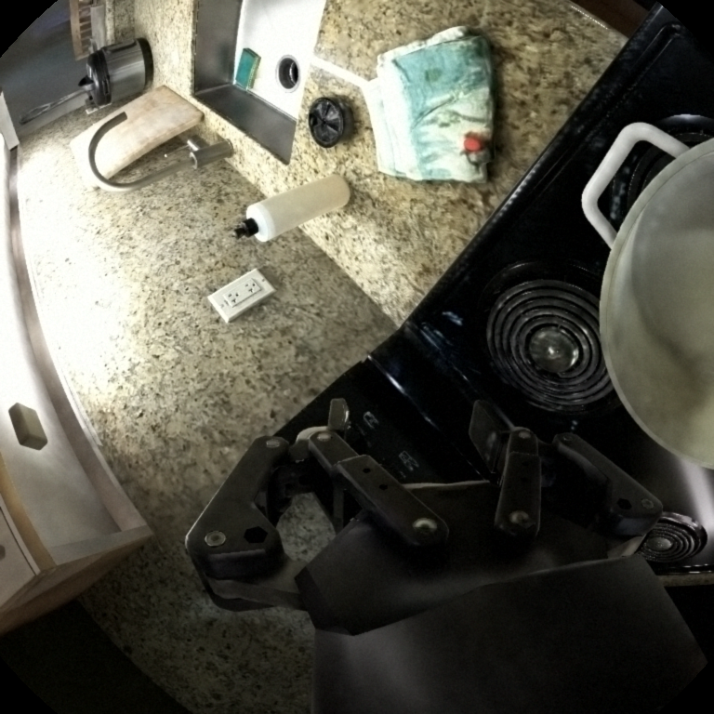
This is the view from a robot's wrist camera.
Judging from the image, how far is the stove coil @ 557,355 from the black sink stopper @ 319,112 (centimetres)? Return JSON.

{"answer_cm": 49.3}

Camera distance of the black sink stopper @ 319,112 (centimetres)? Return JSON.

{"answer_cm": 40.2}

If I'm looking through this camera, how far away is the stove coil @ 557,355 (centimetres)? Return JSON.

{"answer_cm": 33.3}

Judging by depth only, is pixel 411,408 nearer to the viewer than pixel 260,76? Return JSON.

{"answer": true}

Please compare pixel 528,538 and the white soap bottle @ 282,219 and say which is nearer to the camera. Return JSON.

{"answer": "pixel 528,538"}

